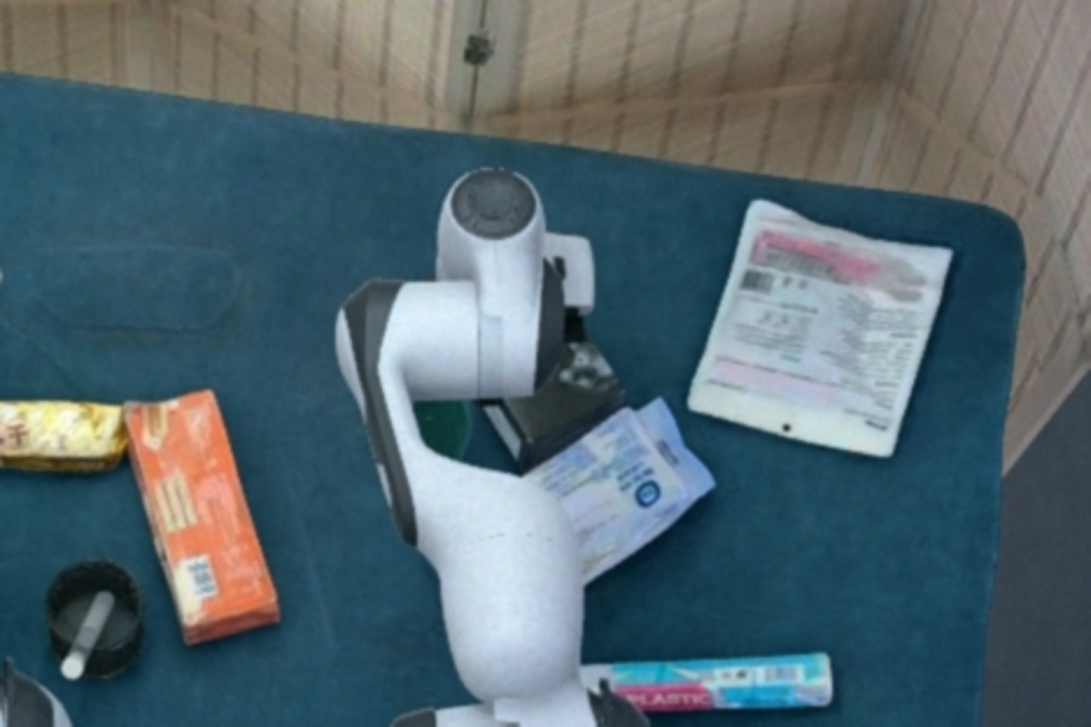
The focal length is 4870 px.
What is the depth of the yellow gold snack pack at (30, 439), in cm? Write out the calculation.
Physical size ≈ 6.3 cm
Opposite edges: (30, 400), (30, 468)
Size in the image = 468 − 400 = 68 px
Depth = focal length × physical size / size in the image = 4870 × 6.3 / 68 = 451.2 cm
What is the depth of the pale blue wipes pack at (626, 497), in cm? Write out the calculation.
Physical size ≈ 11.3 cm
Opposite edges: (585, 436), (653, 537)
Size in the image = √((653 − 585)² + (537 − 436)²) = 122 px
Depth = focal length × physical size / size in the image = 4870 × 11.3 / 122 = 451.1 cm
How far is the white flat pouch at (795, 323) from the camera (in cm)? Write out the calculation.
Physical size ≈ 19.6 cm
Opposite edges: (720, 302), (920, 358)
Size in the image = √((920 − 720)² + (358 − 302)²) = 208 px
Depth = focal length × physical size / size in the image = 4870 × 19.6 / 208 = 458.9 cm
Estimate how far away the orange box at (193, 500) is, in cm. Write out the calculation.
Physical size ≈ 22.9 cm
Opposite edges: (163, 401), (235, 633)
Size in the image = √((235 − 163)² + (633 − 401)²) = 243 px
Depth = focal length × physical size / size in the image = 4870 × 22.9 / 243 = 458.9 cm
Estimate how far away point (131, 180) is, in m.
4.675
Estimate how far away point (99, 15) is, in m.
5.165
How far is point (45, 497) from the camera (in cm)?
454.4
